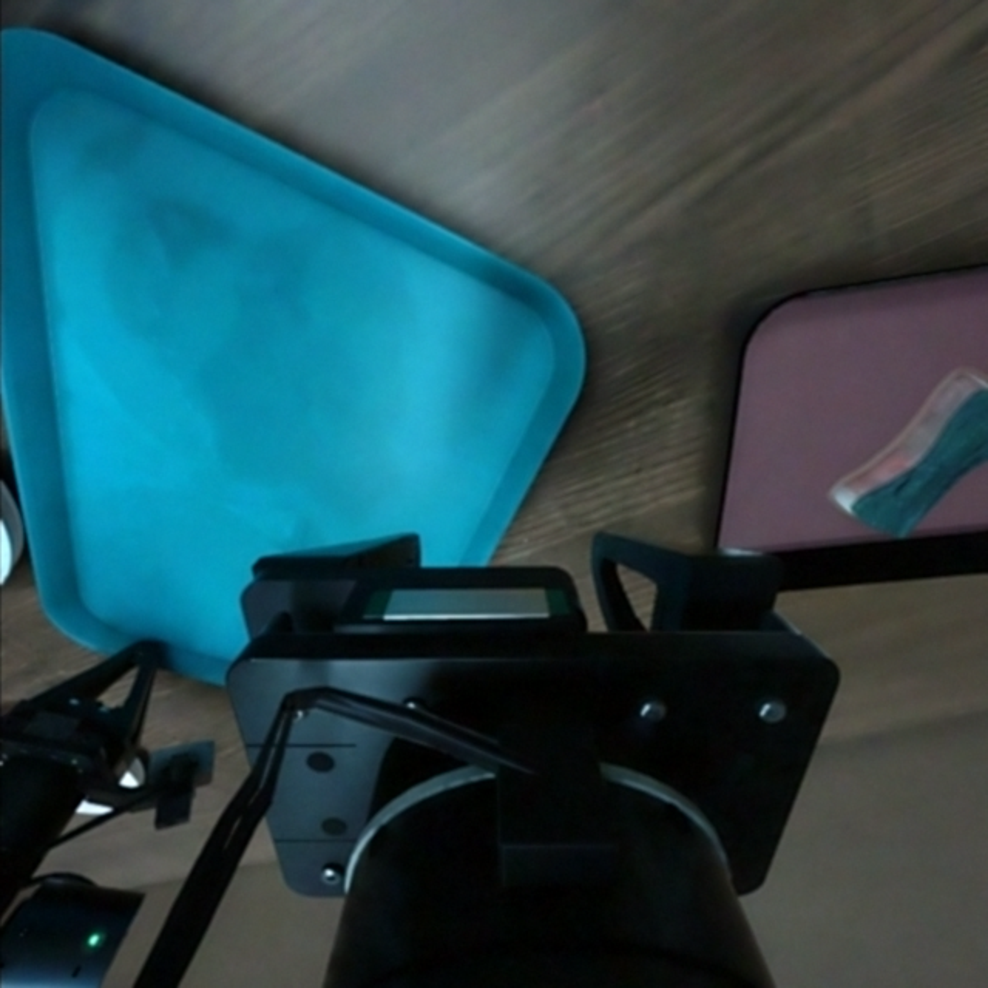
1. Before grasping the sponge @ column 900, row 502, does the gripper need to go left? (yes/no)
no
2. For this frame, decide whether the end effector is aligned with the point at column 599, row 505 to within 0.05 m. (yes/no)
no
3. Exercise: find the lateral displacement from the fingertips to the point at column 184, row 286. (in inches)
From here, 6.8 in left.
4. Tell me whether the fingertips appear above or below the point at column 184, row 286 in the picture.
In the picture, the fingertips are below the point at column 184, row 286.
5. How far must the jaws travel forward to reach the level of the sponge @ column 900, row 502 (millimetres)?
About 80 mm.
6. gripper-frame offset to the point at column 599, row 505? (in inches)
It's 2.7 in right, 1.3 in down and 4.7 in forward in the gripper's frame.
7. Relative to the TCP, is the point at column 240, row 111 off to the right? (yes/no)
no
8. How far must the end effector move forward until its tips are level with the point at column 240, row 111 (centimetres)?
About 8.8 cm, forward only.
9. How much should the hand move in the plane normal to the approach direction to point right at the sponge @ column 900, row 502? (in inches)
You'd move 9.4 in right and 0.5 in down.
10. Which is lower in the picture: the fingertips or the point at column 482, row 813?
In the picture, the point at column 482, row 813 appears lower than the fingertips.
